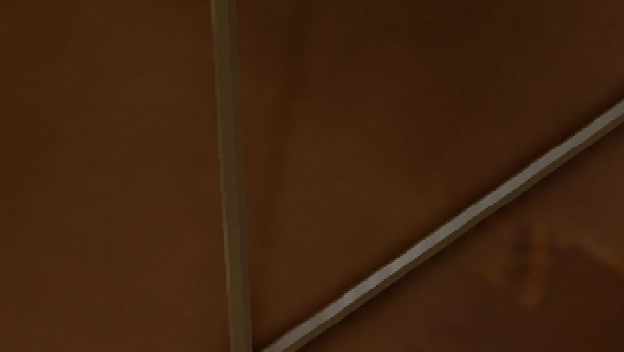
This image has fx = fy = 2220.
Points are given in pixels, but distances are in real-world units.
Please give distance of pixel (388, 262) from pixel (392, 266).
5 mm
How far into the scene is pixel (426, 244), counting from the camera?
1079 mm
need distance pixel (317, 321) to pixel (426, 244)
66 mm
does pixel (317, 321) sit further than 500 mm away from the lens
yes
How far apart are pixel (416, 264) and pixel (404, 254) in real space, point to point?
8 mm
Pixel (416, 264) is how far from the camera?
1078 mm
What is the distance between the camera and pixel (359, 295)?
1067 mm
